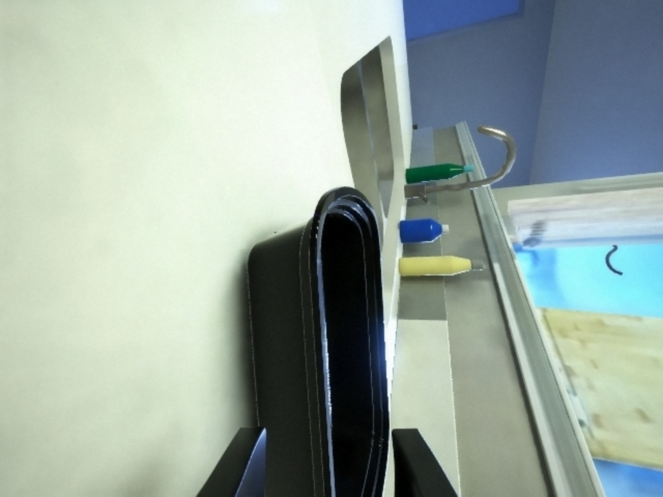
Question: depth of the black plastic takeaway container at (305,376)
a) 139 mm b) 278 mm c) 197 mm
Answer: a) 139 mm

Question: Tell me the along-axis distance from the gripper's tips to the spot at (131,416).
Answer: 9 mm.

Question: Which side of the fingers is the black plastic takeaway container on, and how far over?
Answer: Left by 12 mm.

